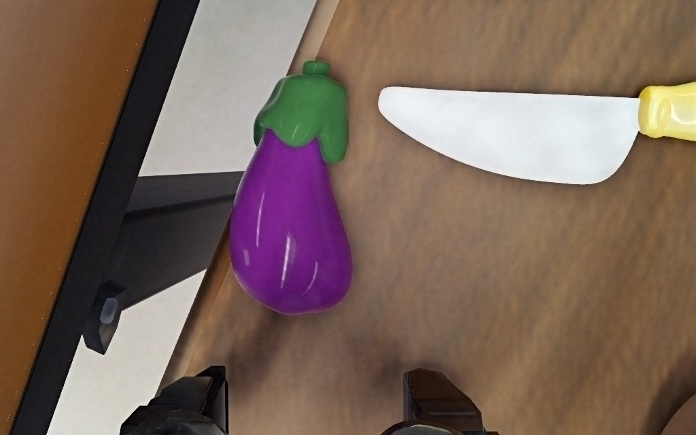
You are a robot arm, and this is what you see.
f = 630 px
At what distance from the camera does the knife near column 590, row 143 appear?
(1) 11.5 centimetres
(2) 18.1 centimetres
2
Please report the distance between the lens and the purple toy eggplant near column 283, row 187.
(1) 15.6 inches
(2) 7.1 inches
2
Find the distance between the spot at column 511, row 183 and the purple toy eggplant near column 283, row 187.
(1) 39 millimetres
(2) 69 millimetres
2
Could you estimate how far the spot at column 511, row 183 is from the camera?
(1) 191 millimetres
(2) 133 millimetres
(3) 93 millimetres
1
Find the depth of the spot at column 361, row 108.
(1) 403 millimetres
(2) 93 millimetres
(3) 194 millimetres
3
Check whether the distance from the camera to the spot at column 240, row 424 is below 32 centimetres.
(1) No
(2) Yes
2
